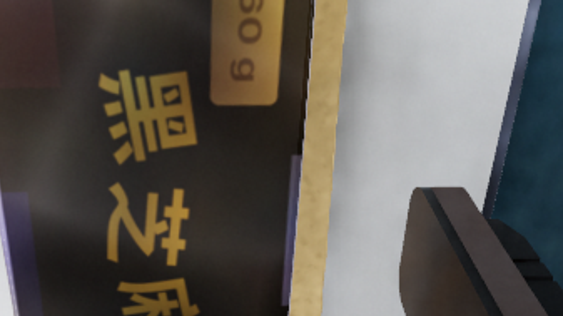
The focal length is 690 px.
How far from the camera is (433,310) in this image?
9.8cm

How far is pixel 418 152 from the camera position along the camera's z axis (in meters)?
0.176

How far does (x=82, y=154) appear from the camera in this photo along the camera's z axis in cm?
10.1

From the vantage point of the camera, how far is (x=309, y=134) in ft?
0.463

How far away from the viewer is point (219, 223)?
108mm

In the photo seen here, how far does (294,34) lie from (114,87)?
0.026 metres

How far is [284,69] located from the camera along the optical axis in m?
0.098

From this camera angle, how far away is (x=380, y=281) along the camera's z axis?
19.3 cm

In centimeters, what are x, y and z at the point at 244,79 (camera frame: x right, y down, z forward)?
(-0.5, -1.1, 9.8)

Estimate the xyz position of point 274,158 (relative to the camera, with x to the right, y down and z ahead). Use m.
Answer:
(-0.001, 0.000, 0.103)

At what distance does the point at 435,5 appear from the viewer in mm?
160

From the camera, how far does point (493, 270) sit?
0.087 meters

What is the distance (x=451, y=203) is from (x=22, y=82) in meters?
0.064

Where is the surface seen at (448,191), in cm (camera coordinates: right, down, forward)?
(2.4, 0.5, 10.4)

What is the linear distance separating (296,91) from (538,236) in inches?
4.88

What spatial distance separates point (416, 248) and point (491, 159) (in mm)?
80
